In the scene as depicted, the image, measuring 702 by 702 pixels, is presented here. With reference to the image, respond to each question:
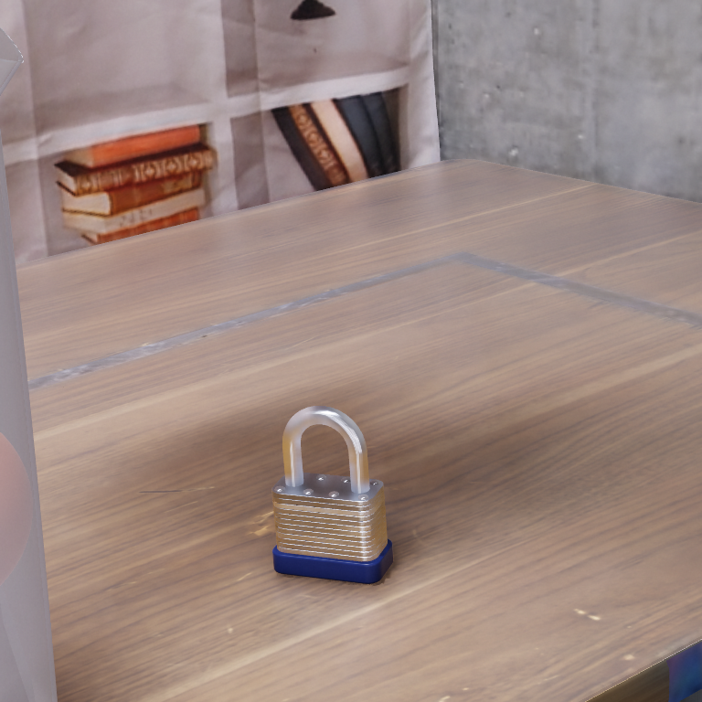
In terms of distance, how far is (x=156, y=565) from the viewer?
0.686m

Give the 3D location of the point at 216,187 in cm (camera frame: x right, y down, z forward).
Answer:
(-11.8, -14.3, 131.2)

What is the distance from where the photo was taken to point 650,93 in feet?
4.081

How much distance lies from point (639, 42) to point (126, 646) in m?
0.800

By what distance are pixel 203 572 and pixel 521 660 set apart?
0.529ft

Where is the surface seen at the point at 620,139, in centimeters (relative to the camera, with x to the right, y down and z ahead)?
(23.1, -18.2, 128.3)

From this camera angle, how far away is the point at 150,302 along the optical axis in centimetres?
107.1

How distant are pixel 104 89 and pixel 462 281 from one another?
36.2 centimetres

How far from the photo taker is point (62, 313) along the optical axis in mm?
1058

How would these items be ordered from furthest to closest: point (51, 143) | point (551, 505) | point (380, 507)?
1. point (51, 143)
2. point (551, 505)
3. point (380, 507)

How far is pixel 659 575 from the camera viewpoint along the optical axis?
0.646 m

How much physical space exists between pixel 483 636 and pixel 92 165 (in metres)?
0.726

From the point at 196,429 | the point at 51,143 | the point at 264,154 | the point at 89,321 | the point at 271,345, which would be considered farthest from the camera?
the point at 264,154

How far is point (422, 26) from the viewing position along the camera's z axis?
55.54 inches

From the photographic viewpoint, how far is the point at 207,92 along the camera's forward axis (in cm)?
128.3

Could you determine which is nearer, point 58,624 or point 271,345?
point 58,624

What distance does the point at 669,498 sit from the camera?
2.347ft

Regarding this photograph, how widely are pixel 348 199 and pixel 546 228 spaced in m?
0.209

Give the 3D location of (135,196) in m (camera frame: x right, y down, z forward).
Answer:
(-0.181, -0.130, 1.260)

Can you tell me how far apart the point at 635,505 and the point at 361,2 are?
77.7 cm

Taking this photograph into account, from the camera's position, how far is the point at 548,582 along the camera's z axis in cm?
64.6

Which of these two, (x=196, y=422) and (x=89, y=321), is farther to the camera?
(x=89, y=321)

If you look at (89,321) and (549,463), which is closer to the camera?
(549,463)
